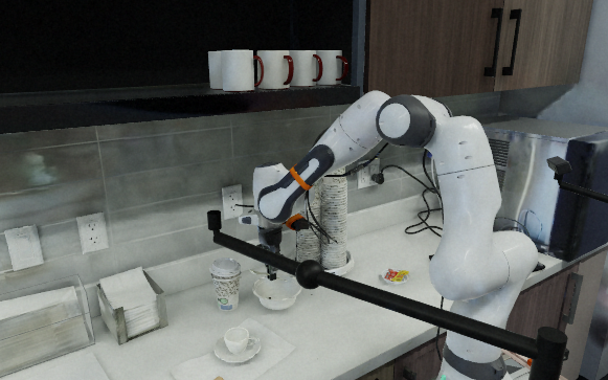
| distance from camera to the mug at (234, 72) | 1.02 m |
| line length the napkin holder at (120, 336) to the white napkin at (192, 375) | 0.25 m |
| lens-to-napkin holder at (120, 336) distance | 1.15 m |
